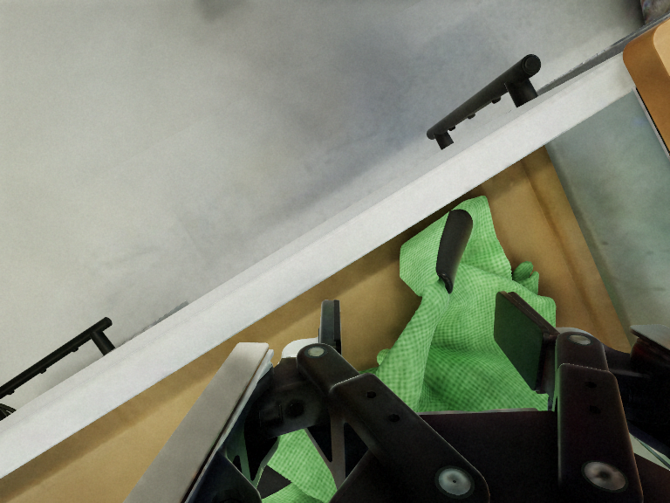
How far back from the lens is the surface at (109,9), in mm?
~640 millimeters
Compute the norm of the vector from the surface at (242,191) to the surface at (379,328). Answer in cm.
~51.6 centimeters
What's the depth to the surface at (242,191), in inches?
~26.5 inches
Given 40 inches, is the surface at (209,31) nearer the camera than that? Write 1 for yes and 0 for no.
1
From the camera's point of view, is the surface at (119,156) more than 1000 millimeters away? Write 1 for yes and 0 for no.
0
